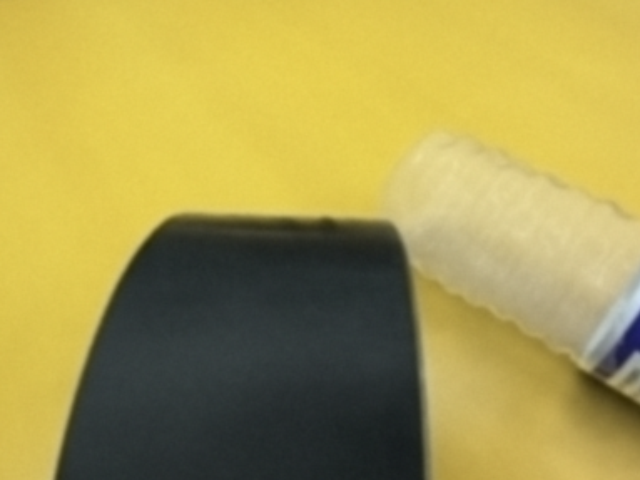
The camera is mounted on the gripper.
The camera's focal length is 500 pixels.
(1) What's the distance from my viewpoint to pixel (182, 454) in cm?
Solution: approximately 6.4cm
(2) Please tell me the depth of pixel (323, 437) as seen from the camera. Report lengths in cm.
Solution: approximately 6.5cm
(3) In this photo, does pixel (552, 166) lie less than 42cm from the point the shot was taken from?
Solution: yep
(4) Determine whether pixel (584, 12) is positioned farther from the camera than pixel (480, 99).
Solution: yep
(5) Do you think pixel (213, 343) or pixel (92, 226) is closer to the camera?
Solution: pixel (213, 343)
